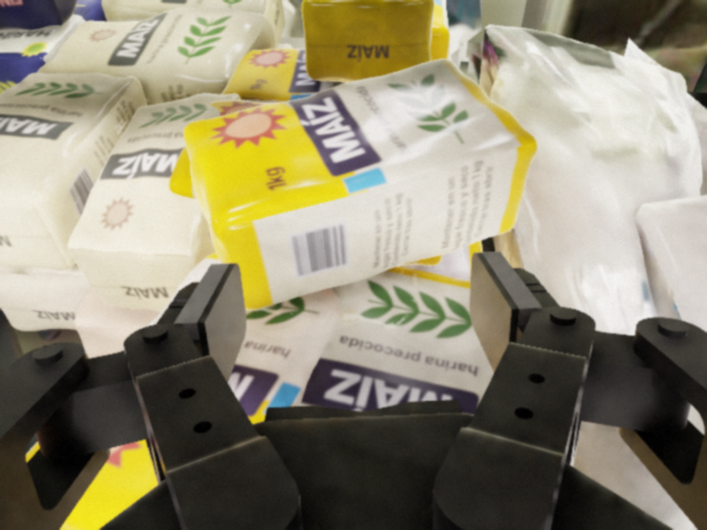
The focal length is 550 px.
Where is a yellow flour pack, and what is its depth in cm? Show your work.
Pixel: (426, 148)
Edge pixels: (207, 220), (525, 130)
Size in pixels = √((525 − 207)² + (220 − 130)²) = 330 px
Actual size ≈ 16.0 cm
Distance from the camera = focal length × actual size ÷ size in pixels = 550 × 16.0 ÷ 330 = 26.7 cm
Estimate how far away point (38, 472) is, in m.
0.102
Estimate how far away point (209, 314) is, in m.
0.119
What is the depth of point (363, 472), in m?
0.073
